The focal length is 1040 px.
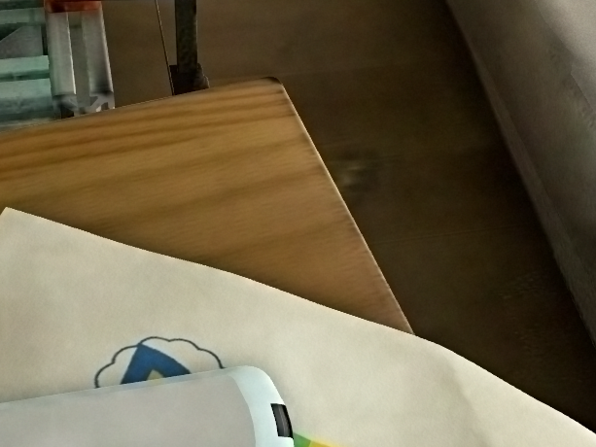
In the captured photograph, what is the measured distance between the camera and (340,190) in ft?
5.478

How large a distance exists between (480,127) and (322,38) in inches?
13.56

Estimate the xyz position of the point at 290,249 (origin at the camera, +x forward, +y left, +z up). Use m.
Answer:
(0.351, 0.003, -0.009)

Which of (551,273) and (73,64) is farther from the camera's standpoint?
(551,273)

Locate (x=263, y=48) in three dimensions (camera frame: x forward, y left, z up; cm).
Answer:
(188.7, 6.1, 31.6)

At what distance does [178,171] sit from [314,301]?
7.3cm

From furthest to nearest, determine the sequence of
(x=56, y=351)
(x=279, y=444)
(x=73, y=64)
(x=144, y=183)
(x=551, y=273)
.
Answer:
1. (x=551, y=273)
2. (x=73, y=64)
3. (x=144, y=183)
4. (x=56, y=351)
5. (x=279, y=444)

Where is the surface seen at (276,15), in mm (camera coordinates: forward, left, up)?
(1951, 40, 388)

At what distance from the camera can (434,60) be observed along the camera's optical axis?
1.894m

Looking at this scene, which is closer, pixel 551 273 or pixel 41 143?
pixel 41 143

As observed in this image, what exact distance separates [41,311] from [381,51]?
5.369ft

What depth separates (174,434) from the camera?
0.909 ft

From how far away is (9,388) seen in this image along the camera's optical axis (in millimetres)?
293

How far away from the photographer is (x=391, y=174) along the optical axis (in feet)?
5.580

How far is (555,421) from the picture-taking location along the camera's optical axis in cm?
31.3

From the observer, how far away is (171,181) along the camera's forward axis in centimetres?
36.8

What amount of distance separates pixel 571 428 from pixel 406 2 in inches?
69.25

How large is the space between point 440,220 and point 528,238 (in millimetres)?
138

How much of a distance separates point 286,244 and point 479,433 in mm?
93

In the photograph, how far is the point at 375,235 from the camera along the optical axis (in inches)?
63.50

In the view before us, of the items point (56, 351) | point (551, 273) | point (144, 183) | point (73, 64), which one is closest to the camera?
point (56, 351)

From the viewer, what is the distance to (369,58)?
6.187 ft
